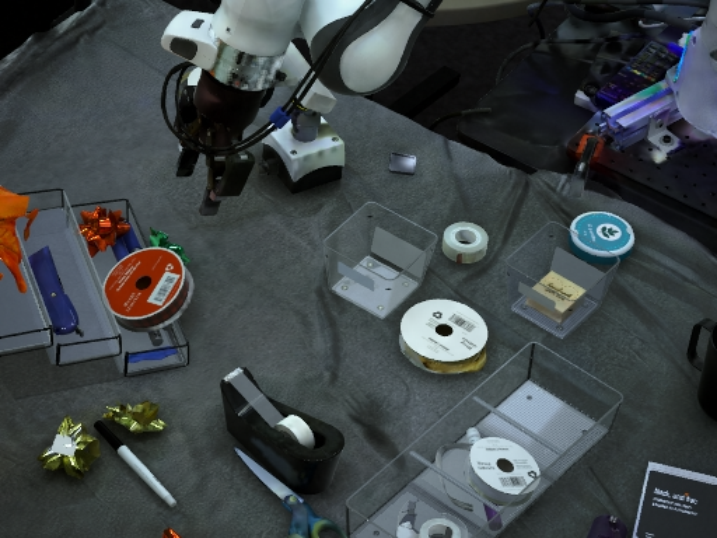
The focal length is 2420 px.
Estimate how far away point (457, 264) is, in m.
2.864
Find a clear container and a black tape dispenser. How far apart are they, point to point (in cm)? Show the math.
Clear container: pixel (377, 283), depth ≈ 273.5 cm
Black tape dispenser: pixel (296, 460), depth ≈ 253.7 cm
Offset in the image plane ≈ 20.3 cm
Depth offset = 273.5 - 253.7 = 19.8 cm
Total distance = √(offset in the image plane² + depth offset²) = √(20.3² + 19.8²) = 28.4 cm
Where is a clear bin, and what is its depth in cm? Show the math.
Position in the image: (581, 252)
Edge pixels: (511, 253), (600, 304)
Span in the image = √((600 - 511)² + (304 - 253)²) = 103 px
True span ≈ 12.3 cm
Distance = focal length · true span / span in the image = 2420 · 12.3 / 103 = 289.0 cm
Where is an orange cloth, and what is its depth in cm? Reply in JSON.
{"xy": [7, 227], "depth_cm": 266.4}
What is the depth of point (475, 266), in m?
2.857
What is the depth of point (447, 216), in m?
2.922
